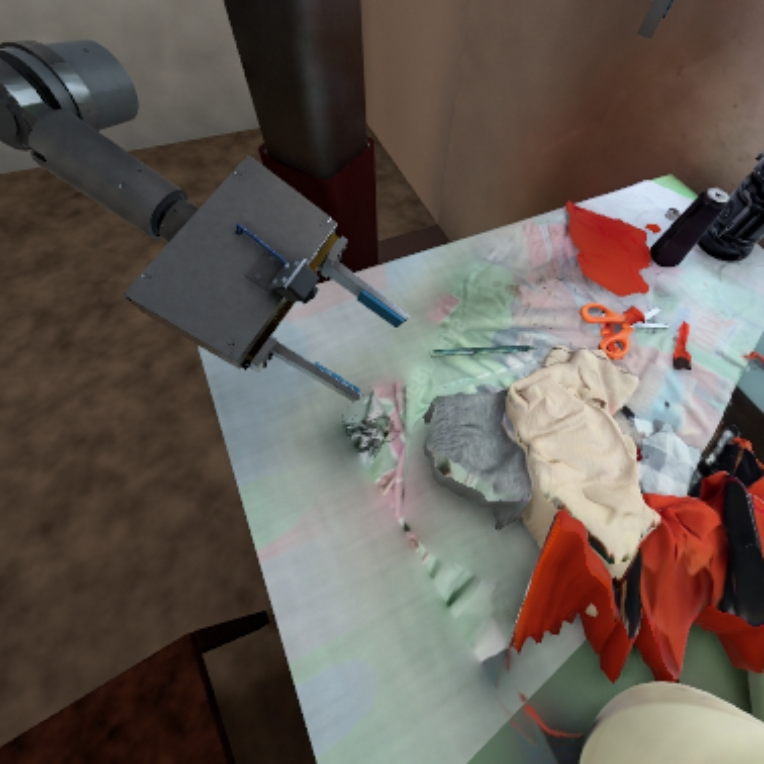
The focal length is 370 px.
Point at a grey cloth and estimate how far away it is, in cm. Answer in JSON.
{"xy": [475, 467], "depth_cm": 38.6}
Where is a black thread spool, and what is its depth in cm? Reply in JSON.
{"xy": [663, 249], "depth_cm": 57.7}
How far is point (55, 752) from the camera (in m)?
0.552
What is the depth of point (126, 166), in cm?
26.1
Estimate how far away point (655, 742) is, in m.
0.250
